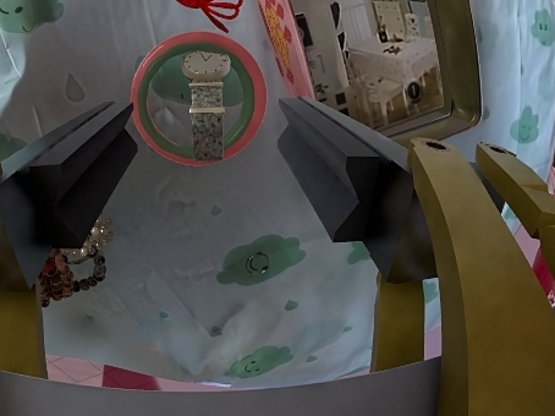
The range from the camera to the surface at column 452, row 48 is 217 millimetres.
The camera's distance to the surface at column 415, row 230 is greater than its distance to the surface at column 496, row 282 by 34 millimetres.
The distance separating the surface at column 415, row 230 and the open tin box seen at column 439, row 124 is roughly 222 millimetres.
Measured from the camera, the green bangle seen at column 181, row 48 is 155 millimetres away.
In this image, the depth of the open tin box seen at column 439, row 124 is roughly 238 millimetres.
